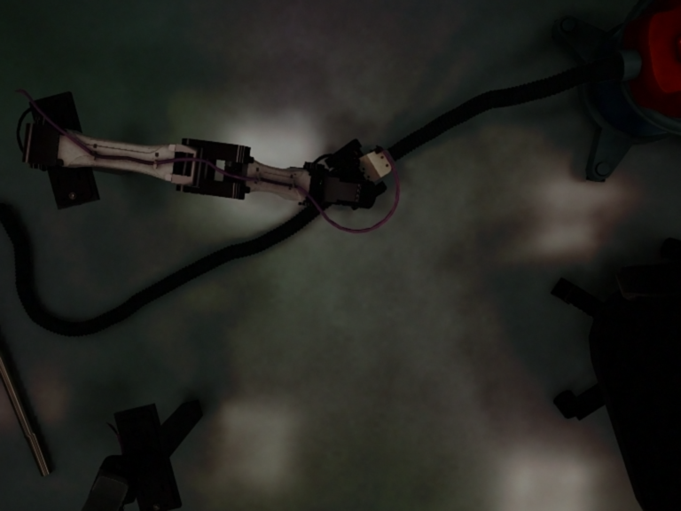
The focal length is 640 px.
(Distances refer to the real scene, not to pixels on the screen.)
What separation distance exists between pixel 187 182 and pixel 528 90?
658mm

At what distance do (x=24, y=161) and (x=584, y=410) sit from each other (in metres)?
1.257

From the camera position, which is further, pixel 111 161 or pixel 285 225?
pixel 285 225

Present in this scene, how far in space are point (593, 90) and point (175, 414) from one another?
1187 mm

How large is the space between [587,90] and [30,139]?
3.727 ft

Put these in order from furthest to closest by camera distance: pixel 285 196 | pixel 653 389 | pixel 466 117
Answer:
pixel 466 117 > pixel 285 196 > pixel 653 389

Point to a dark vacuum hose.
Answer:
(159, 291)

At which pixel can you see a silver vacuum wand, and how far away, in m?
[37,446], 1.568 m

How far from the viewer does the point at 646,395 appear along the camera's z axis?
107.7 cm

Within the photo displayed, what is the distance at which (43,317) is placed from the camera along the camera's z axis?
1.547 m

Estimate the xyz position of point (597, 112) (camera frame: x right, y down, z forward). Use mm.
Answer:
(571, -318, 1421)

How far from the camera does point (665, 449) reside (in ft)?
3.548

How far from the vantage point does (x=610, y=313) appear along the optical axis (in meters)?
1.081

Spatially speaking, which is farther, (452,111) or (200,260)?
(200,260)

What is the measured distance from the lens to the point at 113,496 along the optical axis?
104.5 centimetres

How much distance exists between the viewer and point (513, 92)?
1232mm

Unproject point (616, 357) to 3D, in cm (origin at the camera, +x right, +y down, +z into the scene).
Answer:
(46.5, 17.2, 107.6)

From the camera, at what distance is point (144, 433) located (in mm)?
1231

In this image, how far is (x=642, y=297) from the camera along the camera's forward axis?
1.072 m
